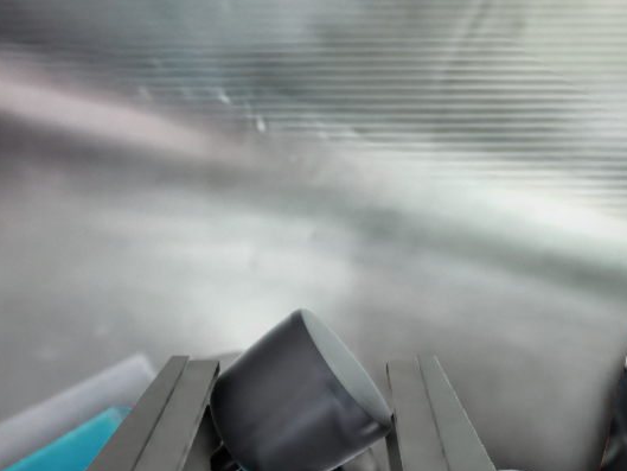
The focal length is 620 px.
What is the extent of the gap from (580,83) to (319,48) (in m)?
0.070

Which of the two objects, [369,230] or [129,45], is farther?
[369,230]

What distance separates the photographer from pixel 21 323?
25.2cm

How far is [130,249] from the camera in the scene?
9.96 inches

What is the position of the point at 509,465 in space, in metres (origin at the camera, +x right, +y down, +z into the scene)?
(0.068, 0.080, 0.215)

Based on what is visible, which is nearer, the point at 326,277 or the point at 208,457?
the point at 208,457

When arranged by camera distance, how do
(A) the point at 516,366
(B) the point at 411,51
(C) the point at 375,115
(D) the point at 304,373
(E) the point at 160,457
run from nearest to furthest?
(E) the point at 160,457
(D) the point at 304,373
(B) the point at 411,51
(C) the point at 375,115
(A) the point at 516,366

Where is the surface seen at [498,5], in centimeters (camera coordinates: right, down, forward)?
(4.2, -5.3, 13.9)

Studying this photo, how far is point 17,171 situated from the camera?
0.267 meters

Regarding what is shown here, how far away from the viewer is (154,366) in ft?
0.799

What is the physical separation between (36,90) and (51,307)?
8.7cm

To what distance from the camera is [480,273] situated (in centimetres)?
22.6

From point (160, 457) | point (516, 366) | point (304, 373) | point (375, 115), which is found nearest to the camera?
point (160, 457)

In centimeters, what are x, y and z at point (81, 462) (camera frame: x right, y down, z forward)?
(-7.9, 7.7, 21.4)

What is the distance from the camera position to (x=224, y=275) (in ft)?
0.803

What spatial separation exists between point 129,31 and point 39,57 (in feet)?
0.179

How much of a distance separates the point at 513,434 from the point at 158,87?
177mm

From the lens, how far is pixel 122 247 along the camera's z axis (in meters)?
0.254

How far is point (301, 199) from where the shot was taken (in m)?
0.239

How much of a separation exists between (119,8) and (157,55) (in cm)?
2.0

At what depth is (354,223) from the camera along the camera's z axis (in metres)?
0.235

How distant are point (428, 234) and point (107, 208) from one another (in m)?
0.132

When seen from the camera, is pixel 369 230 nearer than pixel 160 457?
No
